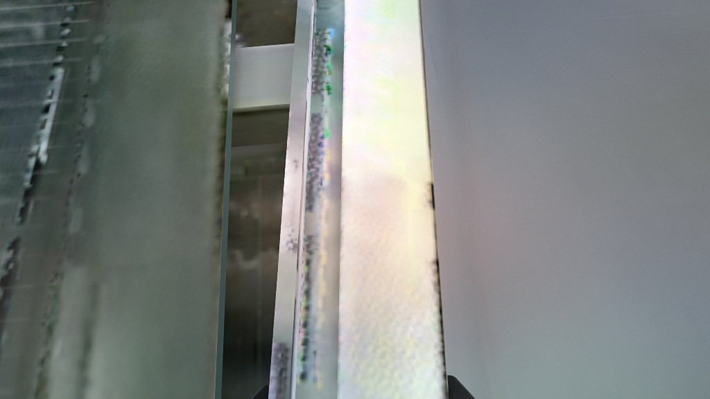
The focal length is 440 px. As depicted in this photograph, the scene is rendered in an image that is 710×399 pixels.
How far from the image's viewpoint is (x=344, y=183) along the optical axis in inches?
4.38

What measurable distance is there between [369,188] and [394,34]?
0.050 meters

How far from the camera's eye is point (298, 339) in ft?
0.354

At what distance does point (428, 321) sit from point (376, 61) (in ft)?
0.239

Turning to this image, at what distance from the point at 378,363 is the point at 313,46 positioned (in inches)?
3.90

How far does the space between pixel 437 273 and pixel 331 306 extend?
0.028 m

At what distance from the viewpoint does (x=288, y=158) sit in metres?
0.117

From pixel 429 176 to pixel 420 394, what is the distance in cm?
5.1

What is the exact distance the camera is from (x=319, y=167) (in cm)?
12.6

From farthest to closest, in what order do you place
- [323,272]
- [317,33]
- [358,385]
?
[317,33], [323,272], [358,385]

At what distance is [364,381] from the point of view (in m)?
0.093

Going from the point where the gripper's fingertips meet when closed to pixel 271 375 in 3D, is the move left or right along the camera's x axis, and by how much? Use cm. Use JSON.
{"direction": "left", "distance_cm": 1.9}

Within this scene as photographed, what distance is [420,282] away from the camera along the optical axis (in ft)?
0.331

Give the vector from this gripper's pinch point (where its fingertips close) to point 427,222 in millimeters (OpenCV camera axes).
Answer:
(17, -43, 0)

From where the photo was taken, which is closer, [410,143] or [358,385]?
[358,385]

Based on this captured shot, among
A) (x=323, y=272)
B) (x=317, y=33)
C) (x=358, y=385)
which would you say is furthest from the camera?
(x=317, y=33)

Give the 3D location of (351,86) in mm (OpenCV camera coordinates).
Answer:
(-1, -32, 122)

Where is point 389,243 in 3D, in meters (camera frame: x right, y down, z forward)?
(0.008, 0.010, 0.105)

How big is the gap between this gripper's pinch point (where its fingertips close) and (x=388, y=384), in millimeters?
18

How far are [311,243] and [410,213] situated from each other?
1.10 inches

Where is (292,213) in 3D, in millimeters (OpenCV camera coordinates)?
(-16, 3, 111)

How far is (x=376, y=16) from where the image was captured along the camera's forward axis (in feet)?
0.432

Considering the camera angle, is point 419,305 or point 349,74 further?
point 349,74

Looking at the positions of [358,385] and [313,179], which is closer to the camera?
[358,385]

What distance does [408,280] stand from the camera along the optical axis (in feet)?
0.332

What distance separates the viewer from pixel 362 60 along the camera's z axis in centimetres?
12.6
